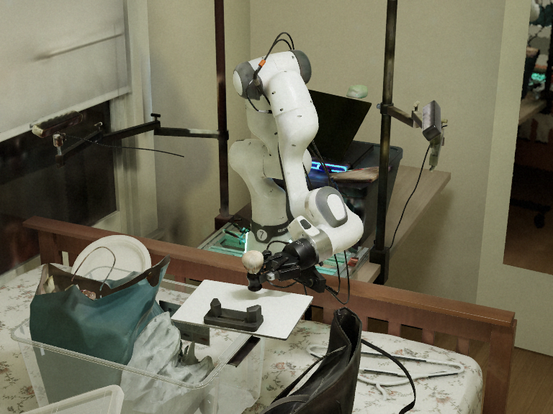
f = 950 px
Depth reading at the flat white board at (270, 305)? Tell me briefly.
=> Approximately 235 centimetres.
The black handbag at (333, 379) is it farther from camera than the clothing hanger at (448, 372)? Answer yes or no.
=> No
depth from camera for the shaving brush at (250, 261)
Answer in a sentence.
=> It's roughly 231 centimetres from the lens.
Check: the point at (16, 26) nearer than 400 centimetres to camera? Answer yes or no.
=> Yes
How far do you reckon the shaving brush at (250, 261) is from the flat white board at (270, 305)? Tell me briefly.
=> Somewhere around 12 centimetres.
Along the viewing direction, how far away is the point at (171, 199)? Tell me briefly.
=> Somewhere near 396 centimetres.
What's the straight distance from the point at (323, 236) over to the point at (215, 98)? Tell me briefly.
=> Around 180 centimetres, point to point.
